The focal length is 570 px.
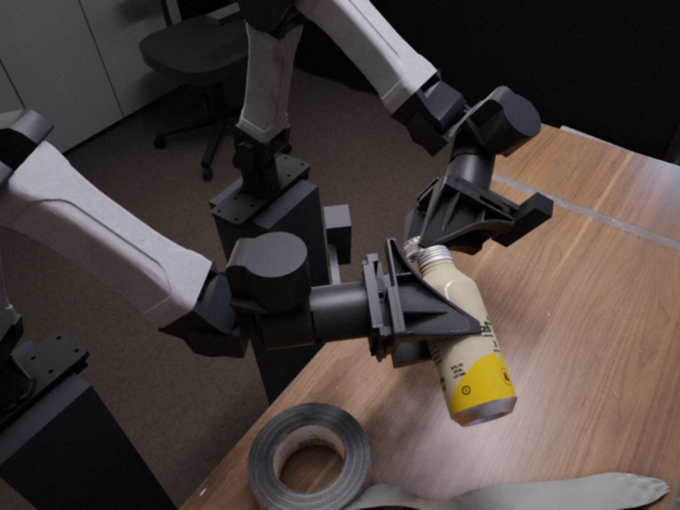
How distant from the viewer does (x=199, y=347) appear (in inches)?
22.23

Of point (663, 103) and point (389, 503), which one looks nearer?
point (389, 503)

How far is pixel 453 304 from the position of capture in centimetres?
53.9

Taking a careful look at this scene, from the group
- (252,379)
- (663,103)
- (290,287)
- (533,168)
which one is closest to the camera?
(290,287)

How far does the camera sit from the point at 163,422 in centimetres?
171.5

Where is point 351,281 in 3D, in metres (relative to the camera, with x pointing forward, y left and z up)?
(2.054, -0.043, -0.095)

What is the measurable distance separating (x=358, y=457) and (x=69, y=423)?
408 millimetres

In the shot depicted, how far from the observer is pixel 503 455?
26.47 inches

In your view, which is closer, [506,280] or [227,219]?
[506,280]

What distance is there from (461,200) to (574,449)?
32.8 centimetres

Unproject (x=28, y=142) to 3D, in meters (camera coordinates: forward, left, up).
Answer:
(0.481, 0.251, 0.092)

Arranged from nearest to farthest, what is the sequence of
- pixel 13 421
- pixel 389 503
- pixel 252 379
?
pixel 389 503, pixel 13 421, pixel 252 379

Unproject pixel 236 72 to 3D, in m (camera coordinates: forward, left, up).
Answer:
(2.293, 0.407, 0.720)

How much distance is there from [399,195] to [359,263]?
0.419 meters

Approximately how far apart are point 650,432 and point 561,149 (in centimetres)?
59.3

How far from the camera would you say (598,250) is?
0.896 m

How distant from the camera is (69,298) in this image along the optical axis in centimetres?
209.0

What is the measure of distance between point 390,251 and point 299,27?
0.401 metres

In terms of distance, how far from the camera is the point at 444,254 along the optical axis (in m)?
0.587

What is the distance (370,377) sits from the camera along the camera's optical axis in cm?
76.1

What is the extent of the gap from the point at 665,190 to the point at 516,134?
512 millimetres

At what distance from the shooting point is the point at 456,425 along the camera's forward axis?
2.309 feet

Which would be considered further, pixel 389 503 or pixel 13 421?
pixel 13 421
